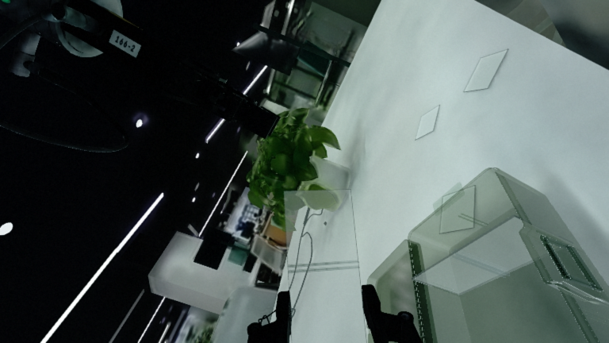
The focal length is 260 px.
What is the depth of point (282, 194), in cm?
68.7
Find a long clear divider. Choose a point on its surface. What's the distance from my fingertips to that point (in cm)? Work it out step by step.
Where the fingertips would meet: at (326, 302), depth ≈ 17.0 cm
Long clear divider: at (331, 239), depth ≈ 17.9 cm
Forward = object depth − fingertip depth = 17.9 − 17.0 = 0.9 cm
Right of the fingertips ≈ 0.4 cm
Down from the fingertips ≈ -4.0 cm
Total distance = √(forward² + right² + down²) = √(0.9² + 0.4² + (-4.0)²) = 4.1 cm
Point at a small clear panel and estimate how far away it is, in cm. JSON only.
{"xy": [479, 77], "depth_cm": 33.7}
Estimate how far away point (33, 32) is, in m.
0.183
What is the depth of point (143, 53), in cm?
17.2
